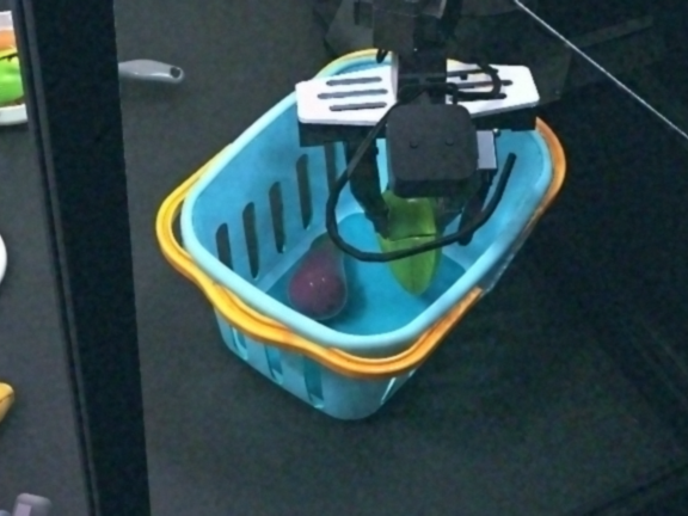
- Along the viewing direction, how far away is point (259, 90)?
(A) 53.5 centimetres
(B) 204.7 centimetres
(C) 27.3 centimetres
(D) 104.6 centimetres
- (D)
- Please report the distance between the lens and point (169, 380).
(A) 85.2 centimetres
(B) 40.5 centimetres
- (A)
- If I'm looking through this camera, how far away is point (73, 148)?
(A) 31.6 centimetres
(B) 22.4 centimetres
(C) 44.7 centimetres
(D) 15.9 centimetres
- (A)
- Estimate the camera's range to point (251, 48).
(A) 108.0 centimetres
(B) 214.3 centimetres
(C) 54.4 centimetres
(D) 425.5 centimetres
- (A)
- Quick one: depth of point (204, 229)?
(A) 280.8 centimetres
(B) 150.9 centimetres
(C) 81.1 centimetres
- (C)
